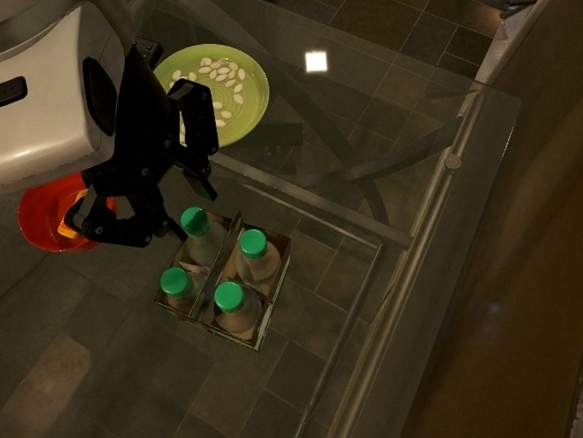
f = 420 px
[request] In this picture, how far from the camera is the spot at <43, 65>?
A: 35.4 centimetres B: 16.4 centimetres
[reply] B
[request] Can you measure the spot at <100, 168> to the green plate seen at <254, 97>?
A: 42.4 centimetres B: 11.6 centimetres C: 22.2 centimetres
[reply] A
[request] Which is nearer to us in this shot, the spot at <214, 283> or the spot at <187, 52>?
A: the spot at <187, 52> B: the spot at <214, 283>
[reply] B
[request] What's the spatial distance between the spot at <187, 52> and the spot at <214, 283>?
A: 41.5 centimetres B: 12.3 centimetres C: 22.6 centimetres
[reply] A
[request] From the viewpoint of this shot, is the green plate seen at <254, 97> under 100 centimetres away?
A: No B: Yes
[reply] B
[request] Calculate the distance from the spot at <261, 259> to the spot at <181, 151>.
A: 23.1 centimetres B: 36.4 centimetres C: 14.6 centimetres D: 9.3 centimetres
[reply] C
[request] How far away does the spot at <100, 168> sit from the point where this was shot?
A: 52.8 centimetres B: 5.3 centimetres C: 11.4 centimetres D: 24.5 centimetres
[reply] D
